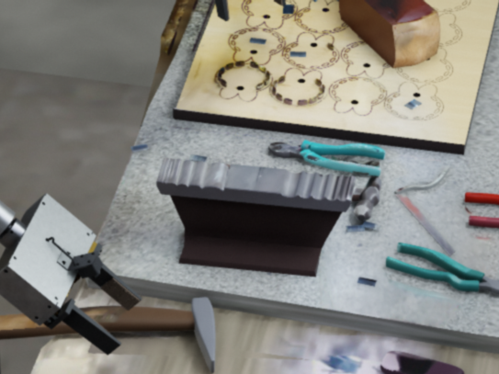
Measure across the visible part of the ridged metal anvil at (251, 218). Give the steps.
True size ≈ 13.6 cm
Edges: (247, 269), (257, 166)
Apparent size = √((257 - 247)² + (269 - 166)²) = 103 px
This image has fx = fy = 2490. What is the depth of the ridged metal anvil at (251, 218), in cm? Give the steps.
Depth = focal length × true size / apparent size = 2490 × 13.6 / 103 = 328.8 cm
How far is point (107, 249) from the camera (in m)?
3.29
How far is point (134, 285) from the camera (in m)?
3.25
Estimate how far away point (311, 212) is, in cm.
323.7
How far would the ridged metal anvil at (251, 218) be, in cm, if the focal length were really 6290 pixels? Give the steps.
Depth = focal length × true size / apparent size = 6290 × 13.6 / 103 = 830.5 cm
